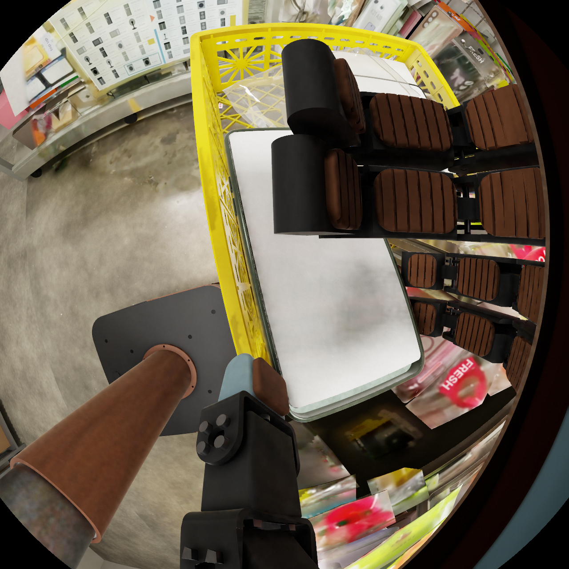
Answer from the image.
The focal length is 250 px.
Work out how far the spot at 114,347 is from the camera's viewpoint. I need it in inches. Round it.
26 inches

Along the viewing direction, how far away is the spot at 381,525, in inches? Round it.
4 inches

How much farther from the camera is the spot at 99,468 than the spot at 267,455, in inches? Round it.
5 inches

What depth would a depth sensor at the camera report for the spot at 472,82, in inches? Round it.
8 inches

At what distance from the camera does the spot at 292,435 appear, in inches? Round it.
3 inches

